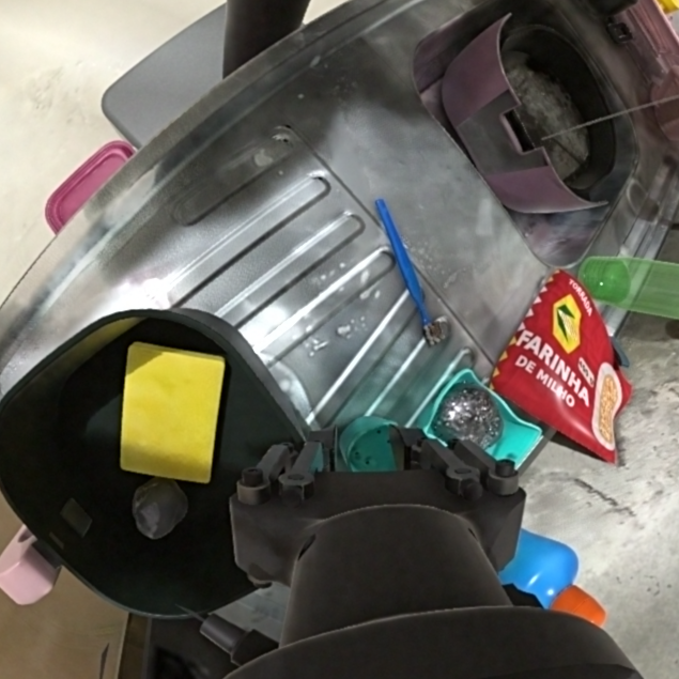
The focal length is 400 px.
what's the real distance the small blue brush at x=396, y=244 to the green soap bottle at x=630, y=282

28.4 centimetres

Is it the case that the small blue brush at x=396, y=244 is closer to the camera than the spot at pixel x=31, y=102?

yes

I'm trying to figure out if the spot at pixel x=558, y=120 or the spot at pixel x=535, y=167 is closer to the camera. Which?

the spot at pixel x=535, y=167

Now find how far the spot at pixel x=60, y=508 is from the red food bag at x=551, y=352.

49.4 centimetres

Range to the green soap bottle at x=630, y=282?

37.1 centimetres

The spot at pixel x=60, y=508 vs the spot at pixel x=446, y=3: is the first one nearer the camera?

yes

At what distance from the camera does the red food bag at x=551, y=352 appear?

39.1 centimetres

